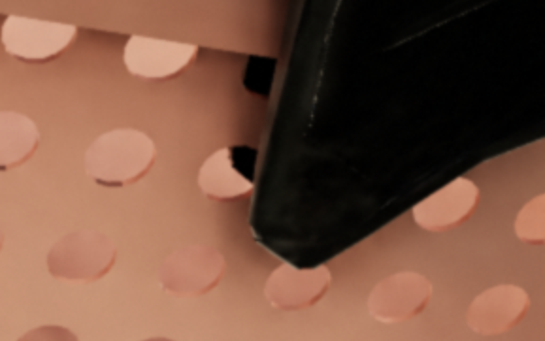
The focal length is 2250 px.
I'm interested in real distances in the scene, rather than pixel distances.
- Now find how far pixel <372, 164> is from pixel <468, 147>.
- approx. 1.2 centimeters
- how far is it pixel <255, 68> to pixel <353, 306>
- approx. 4.1 centimeters
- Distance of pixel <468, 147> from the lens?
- approx. 27.3 centimeters
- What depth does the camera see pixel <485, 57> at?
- approx. 26.6 centimeters
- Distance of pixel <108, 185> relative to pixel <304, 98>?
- approx. 3.1 centimeters
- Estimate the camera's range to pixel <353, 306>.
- approx. 30.2 centimeters
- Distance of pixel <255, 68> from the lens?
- approx. 27.8 centimeters
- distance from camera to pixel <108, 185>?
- approx. 27.9 centimeters
